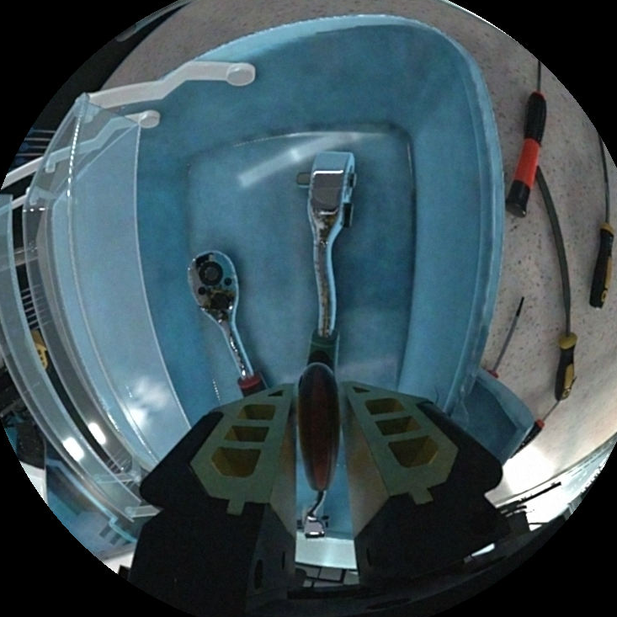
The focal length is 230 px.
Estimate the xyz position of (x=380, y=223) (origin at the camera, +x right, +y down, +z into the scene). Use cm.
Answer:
(3.6, -4.2, 10.5)

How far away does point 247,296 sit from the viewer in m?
0.138

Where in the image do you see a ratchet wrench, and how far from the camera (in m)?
(213, 284), 0.118 m

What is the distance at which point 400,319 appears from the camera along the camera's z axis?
4.69 inches

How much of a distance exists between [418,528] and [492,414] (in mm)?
59

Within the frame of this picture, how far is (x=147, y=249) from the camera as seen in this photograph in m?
0.106

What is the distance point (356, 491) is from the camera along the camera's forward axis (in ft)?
0.177

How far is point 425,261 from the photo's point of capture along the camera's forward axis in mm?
88

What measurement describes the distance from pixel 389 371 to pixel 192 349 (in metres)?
0.134

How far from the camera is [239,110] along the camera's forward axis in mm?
74

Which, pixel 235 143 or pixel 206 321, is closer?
pixel 235 143

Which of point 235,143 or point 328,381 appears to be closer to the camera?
point 328,381

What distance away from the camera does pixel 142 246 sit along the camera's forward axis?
0.334 feet

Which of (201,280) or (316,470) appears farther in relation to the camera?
(201,280)

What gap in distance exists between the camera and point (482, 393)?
62 millimetres

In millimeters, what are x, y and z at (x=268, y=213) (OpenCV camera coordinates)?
(-22, -52, 118)

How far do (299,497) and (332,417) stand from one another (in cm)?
14.3

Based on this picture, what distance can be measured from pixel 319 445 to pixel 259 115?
14.2 centimetres
